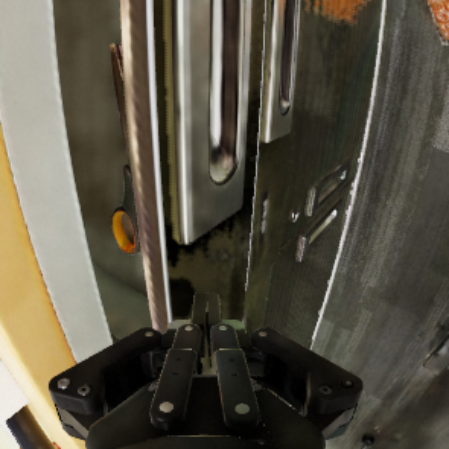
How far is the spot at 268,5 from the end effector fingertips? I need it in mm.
250 millimeters.
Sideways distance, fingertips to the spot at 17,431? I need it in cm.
Left 24.6 centimeters.
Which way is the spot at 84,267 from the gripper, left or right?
Left.
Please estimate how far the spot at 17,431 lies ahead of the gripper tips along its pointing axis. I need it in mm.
76 millimeters.
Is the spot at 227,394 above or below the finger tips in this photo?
Below.
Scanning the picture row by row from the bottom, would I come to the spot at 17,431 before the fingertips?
Yes.
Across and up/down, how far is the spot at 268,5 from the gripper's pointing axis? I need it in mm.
Right 51 millimeters, then up 216 millimeters.
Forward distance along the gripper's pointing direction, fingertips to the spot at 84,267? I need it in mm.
7 millimeters.
